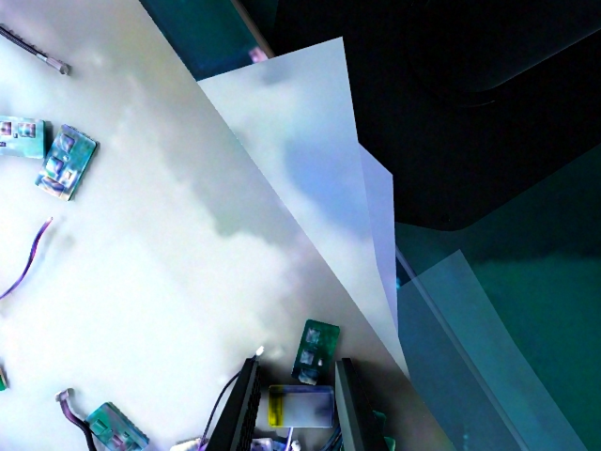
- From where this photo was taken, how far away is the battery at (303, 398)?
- ~138 millimeters
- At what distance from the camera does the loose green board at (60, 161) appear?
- ~128 millimeters
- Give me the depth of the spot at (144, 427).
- ~146 millimeters
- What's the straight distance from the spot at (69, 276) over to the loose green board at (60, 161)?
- ~56 millimeters
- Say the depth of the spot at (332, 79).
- ~127 millimeters
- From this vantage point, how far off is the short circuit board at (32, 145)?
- ~126 millimeters
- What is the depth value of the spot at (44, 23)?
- ~124 millimeters
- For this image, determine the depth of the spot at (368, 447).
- ~90 millimeters
